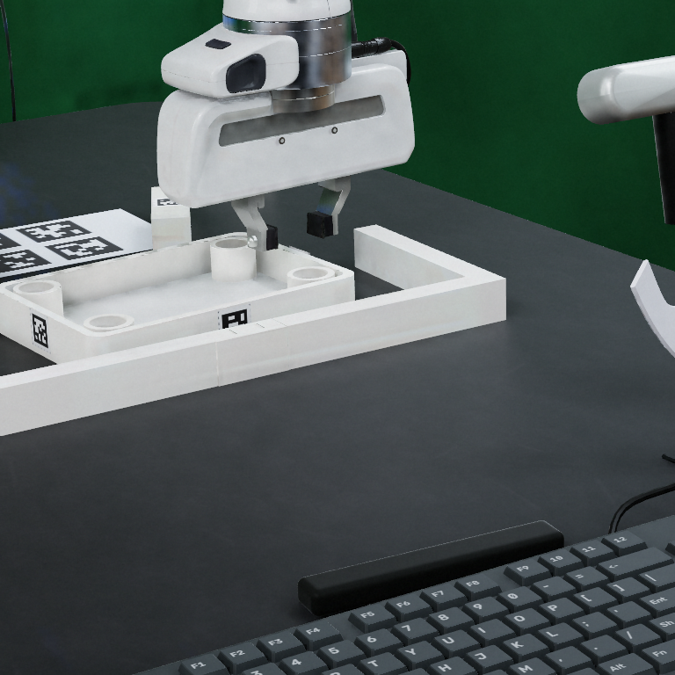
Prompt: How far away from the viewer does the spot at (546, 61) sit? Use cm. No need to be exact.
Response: 241

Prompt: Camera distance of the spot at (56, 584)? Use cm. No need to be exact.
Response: 99

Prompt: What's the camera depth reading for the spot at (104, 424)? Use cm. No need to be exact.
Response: 119

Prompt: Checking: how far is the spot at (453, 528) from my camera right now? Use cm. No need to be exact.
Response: 103

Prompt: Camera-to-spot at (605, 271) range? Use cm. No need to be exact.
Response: 146

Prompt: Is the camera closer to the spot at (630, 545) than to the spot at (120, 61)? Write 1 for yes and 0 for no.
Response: 1

